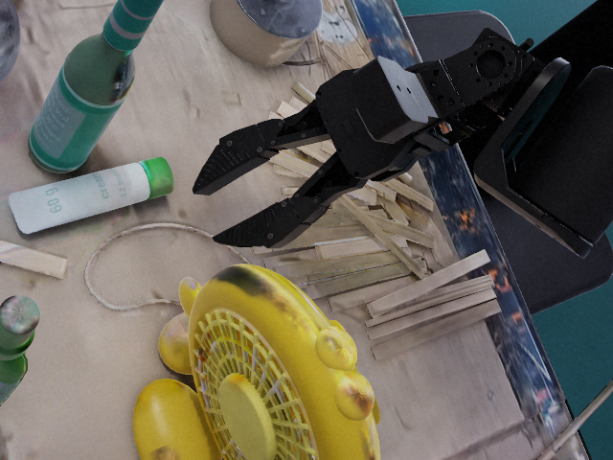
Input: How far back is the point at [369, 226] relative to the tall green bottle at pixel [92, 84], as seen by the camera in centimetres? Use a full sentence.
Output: Seen from the camera, the point at [369, 226] lies further off than the tall green bottle at pixel [92, 84] by about 25.2 cm.
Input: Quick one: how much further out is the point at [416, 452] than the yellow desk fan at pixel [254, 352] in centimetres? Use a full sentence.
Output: Behind the yellow desk fan at pixel [254, 352], at a greater camera distance, sits the point at [416, 452], by 22.9 cm.
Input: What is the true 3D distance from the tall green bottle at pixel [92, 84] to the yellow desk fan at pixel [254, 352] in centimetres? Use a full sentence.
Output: The direct distance between the tall green bottle at pixel [92, 84] and the yellow desk fan at pixel [254, 352] works out to 21.7 cm.
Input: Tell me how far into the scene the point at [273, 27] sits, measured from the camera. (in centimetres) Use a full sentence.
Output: By my estimate, the point at [273, 27] is 80.1 cm from the camera.
